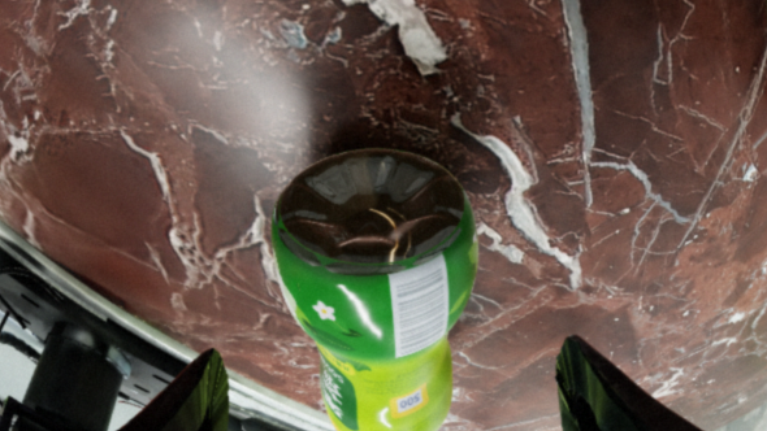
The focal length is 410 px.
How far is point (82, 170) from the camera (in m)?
0.153
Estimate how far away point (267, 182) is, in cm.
15.9
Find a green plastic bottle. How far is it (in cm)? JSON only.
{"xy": [381, 301], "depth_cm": 10.3}
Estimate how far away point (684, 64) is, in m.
0.118
